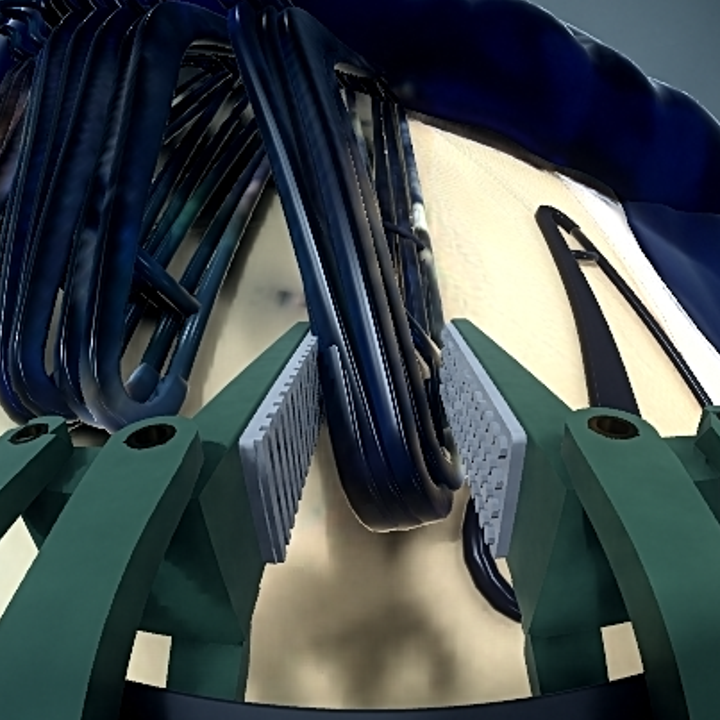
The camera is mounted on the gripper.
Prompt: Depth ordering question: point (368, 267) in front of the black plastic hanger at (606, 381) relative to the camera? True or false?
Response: true

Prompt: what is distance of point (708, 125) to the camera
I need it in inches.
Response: It's 11.4 inches away.

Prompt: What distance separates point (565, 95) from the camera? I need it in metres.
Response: Around 0.296 metres.

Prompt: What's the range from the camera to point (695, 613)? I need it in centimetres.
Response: It's roughly 1.7 centimetres from the lens.

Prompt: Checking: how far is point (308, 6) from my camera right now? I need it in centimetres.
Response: It's about 29.7 centimetres away.

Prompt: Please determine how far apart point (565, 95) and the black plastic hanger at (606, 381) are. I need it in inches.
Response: Roughly 11.0 inches.

